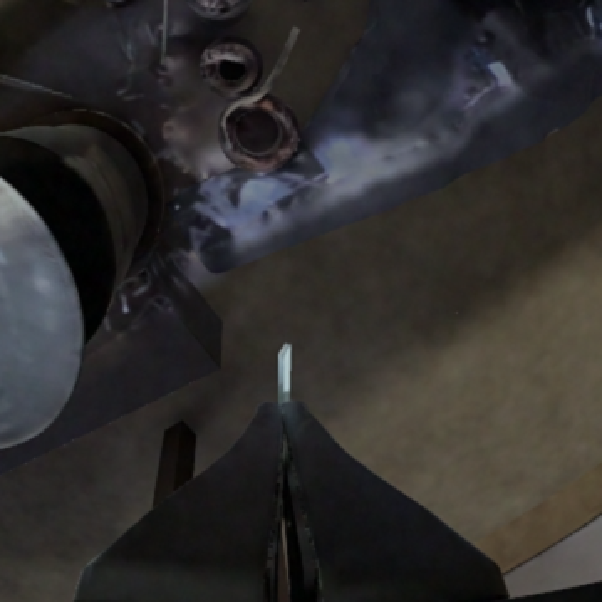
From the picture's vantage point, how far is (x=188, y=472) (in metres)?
0.873

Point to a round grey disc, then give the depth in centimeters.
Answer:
(4,319), 41.6 centimeters

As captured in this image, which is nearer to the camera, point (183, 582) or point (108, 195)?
point (183, 582)

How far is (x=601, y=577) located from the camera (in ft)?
0.631

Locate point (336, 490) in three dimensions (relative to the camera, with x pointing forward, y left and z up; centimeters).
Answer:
(6.9, -0.5, -2.5)

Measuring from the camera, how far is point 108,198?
0.528 metres

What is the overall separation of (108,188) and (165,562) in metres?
0.553

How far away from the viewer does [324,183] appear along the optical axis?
0.746 m

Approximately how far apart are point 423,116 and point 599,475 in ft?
2.060

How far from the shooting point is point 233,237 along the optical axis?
2.679 ft

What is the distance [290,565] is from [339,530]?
47 mm

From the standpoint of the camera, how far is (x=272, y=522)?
0.200 feet

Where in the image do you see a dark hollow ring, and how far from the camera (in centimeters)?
(225, 46), 63.8 centimeters

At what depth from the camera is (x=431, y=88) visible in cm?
72.7

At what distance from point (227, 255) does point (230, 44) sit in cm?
32.2

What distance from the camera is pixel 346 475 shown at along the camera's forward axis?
75 mm

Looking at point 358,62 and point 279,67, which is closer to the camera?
point 279,67

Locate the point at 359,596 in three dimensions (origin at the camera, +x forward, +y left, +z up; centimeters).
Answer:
(4.6, -0.6, -2.8)

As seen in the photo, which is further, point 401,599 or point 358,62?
point 358,62
